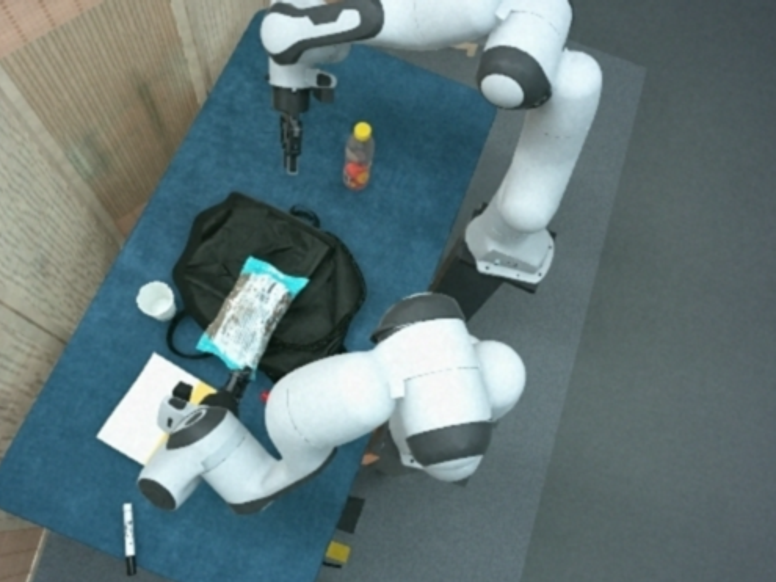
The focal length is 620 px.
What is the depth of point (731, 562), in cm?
211.5
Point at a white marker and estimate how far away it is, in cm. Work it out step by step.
Pixel: (130, 551)
Edges: (128, 503), (131, 575)
Size in the image = √((131 − 128)² + (575 − 503)²) = 72 px
Physical size ≈ 14.0 cm
Depth = focal length × physical size ÷ size in the image = 620 × 14.0 ÷ 72 = 120.6 cm
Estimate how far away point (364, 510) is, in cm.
204.2
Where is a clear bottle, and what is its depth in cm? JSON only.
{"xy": [355, 152], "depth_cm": 139.8}
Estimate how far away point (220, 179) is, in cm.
153.7
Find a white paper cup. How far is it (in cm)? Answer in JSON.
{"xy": [151, 305], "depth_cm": 141.6}
